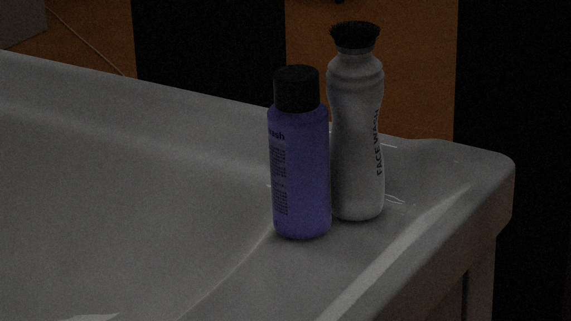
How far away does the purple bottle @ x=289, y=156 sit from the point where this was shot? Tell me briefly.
About 802 mm from the camera.
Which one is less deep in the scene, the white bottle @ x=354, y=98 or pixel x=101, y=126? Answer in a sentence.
It's the white bottle @ x=354, y=98.
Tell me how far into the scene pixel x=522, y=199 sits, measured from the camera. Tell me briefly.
Somewhere near 1287 mm.
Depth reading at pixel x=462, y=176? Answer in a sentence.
I'd say 846 mm.
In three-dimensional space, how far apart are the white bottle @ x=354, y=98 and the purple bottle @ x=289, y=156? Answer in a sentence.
They're about 61 mm apart.
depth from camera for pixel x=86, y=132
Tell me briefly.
Somewhere near 1015 mm.
